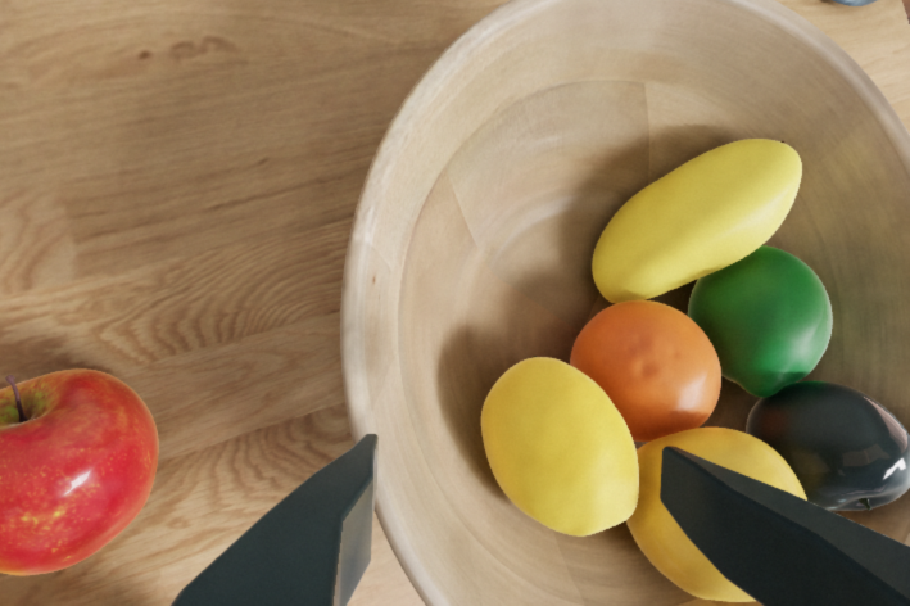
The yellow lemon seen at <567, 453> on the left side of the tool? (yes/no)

no

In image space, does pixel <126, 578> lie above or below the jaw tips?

below

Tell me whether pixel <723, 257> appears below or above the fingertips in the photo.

above

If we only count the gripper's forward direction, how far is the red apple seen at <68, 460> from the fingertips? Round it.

3 centimetres

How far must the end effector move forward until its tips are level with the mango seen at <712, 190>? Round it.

11 centimetres

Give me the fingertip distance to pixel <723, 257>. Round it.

19 centimetres

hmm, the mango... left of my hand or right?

right

